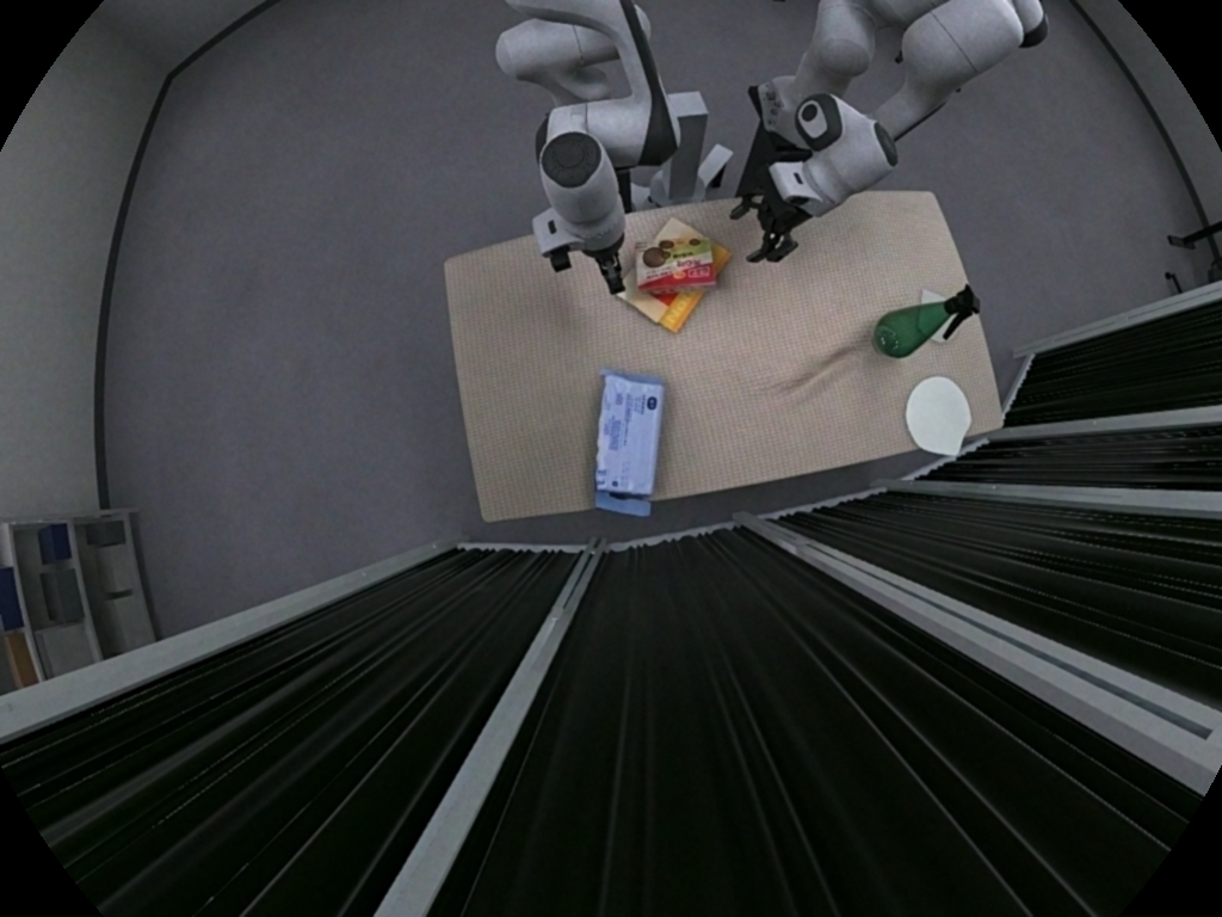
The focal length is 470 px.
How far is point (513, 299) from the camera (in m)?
0.911
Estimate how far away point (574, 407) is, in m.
0.900
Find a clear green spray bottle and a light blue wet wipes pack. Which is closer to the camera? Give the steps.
Clear green spray bottle: at (901, 324), depth ~ 72.7 cm
Light blue wet wipes pack: at (636, 473), depth ~ 82.4 cm
Compare the depths: 72.7 < 82.4
Closer to the camera: clear green spray bottle
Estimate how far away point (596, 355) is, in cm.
89.9
